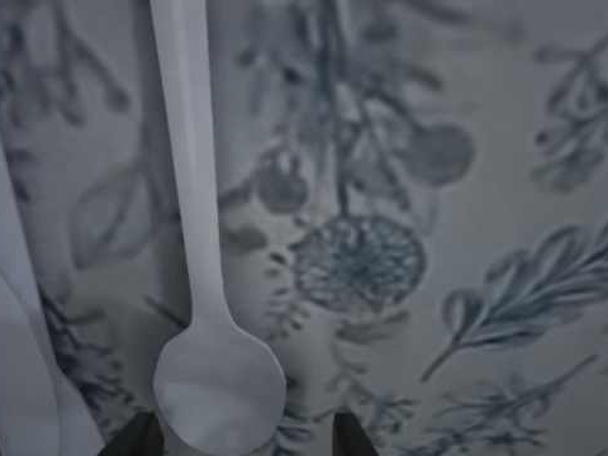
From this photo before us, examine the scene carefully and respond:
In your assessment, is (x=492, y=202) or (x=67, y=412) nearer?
(x=492, y=202)

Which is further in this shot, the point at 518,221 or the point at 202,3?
the point at 518,221

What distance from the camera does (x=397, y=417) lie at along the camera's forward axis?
0.154 m

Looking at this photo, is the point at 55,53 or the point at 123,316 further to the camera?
the point at 123,316

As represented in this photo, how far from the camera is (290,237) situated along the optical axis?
11.9 centimetres

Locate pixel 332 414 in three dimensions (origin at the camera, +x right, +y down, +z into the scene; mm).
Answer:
(8, 52, 153)

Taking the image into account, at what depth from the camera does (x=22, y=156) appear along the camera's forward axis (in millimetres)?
107

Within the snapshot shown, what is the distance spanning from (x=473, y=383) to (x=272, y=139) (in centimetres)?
8.8

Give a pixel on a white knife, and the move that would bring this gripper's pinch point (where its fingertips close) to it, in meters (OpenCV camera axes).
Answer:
[10,253], offset (-0.048, -0.046, -0.023)

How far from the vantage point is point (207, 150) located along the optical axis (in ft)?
0.324

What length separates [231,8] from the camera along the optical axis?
93 mm

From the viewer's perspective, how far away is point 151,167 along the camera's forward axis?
0.109 meters

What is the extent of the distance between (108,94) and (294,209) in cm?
4.3

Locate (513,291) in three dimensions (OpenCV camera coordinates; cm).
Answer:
(4.9, 1.5, 12.9)

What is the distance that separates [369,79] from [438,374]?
83 mm

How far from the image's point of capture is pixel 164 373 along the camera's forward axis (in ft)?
0.431

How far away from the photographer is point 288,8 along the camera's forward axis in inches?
3.66

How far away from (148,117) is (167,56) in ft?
0.053

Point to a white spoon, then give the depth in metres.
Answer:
[238,375], 0.139 metres
